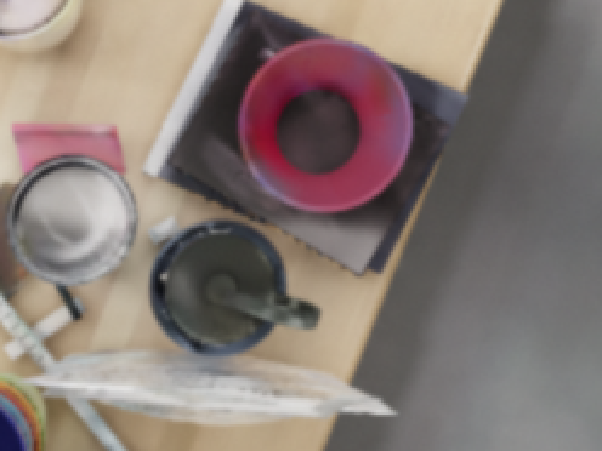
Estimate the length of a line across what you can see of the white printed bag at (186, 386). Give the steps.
Real size ~ 23.0 cm
Opposite edges: (46, 372), (387, 406)
Size in pixels = sqrt((387 - 46)**2 + (406 - 372)**2) = 343 px
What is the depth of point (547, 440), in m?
2.069
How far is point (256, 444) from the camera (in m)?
1.056
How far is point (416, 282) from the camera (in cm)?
205.8
